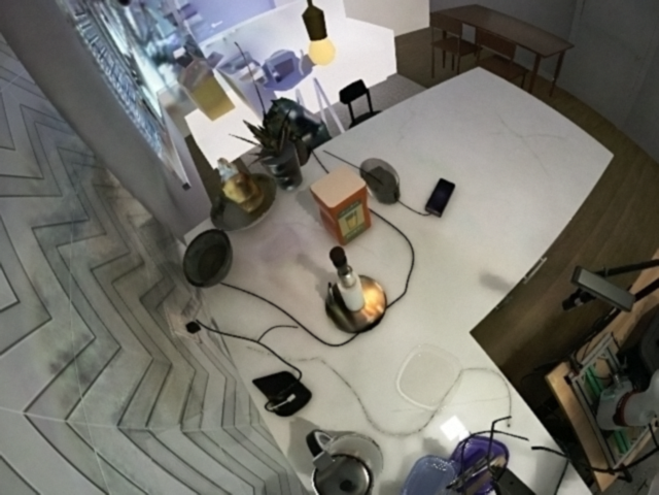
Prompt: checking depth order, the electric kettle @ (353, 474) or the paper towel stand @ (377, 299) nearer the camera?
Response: the electric kettle

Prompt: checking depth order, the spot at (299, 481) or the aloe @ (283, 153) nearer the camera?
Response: the spot at (299, 481)

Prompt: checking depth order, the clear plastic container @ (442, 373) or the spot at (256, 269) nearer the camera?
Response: the clear plastic container @ (442, 373)

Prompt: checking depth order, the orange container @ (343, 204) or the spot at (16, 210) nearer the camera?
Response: the spot at (16, 210)

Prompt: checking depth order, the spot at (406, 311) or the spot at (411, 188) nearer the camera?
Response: the spot at (406, 311)

